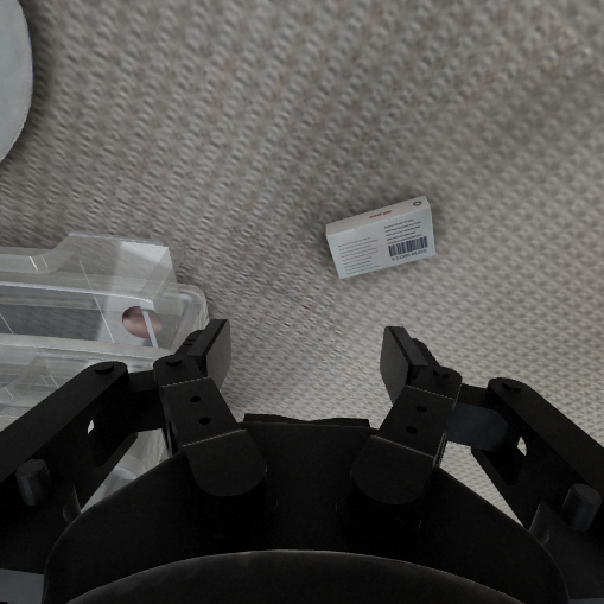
Question: What would a ruler say the small white box at (387, 241) is, lengthwise?
Answer: 5.5 cm

Question: How much jaw opening does the small white box at (387, 241) require?
Answer: 3.3 cm

